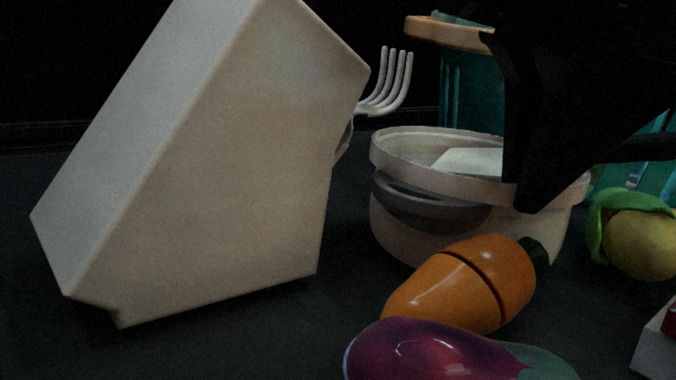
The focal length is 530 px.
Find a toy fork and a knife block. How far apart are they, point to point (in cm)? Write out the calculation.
Toy fork: at (368, 107), depth ~ 24.2 cm
Knife block: at (122, 234), depth ~ 18.7 cm
Offset across the image ~ 10.5 cm
Depth offset = 24.2 - 18.7 = 5.5 cm
Straight-line distance = sqrt(offset across the image**2 + depth offset**2) = sqrt(10.5**2 + 5.5**2) = 11.9 cm
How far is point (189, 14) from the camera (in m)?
0.22
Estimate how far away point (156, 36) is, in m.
0.23
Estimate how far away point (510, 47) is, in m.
0.23
